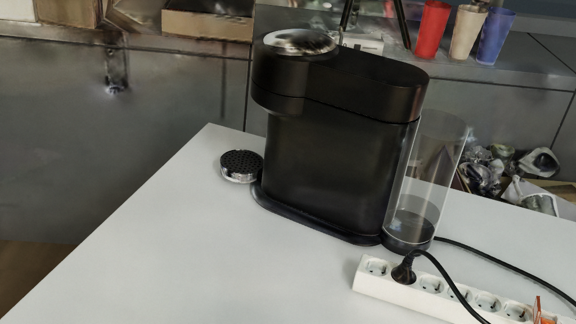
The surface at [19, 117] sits 163 centimeters from the camera.
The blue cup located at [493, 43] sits 156 centimeters from the camera.
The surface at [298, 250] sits 90 centimeters from the camera.
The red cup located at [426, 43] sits 155 centimeters from the camera.
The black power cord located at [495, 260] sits 91 centimeters from the camera.
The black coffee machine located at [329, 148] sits 88 centimeters from the camera.
